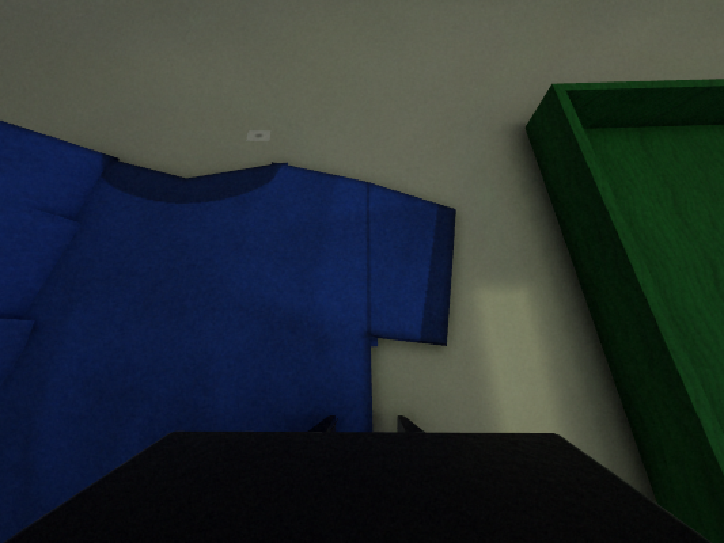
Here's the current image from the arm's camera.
How far does the camera sit from the surface at 357,414 (inches)? Roughly is fine.

About 6 in

For this image, determine the depth of the surface at 663,475. [inches] Roughly is fine.

About 5 in

Report the depth value at the surface at 700,135. [inches] Roughly is fine.

About 9 in

